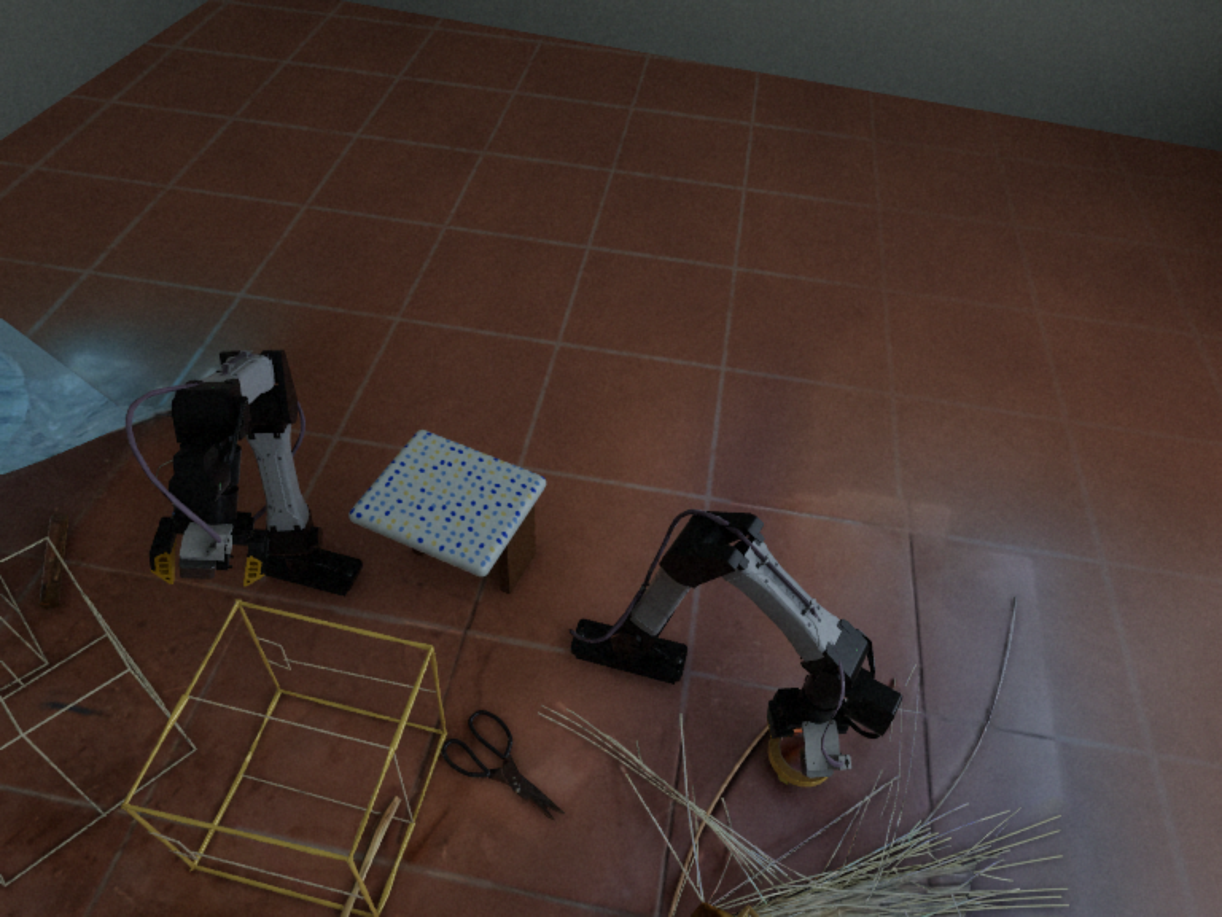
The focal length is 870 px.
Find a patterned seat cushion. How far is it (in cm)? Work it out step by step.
Position in the image: (473, 487)
Endpoints: (383, 472), (516, 529)
Size in the image = sqrt((516 - 383)^2 + (529 - 472)^2) = 145 px
Physical size ≈ 25.6 cm
Depth = focal length * physical size / size in the image = 870 * 25.6 / 145 = 153.6 cm
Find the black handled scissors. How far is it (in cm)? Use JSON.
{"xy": [537, 799], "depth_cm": 136.9}
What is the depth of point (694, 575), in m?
1.201
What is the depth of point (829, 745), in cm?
129.6
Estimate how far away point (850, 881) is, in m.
1.318
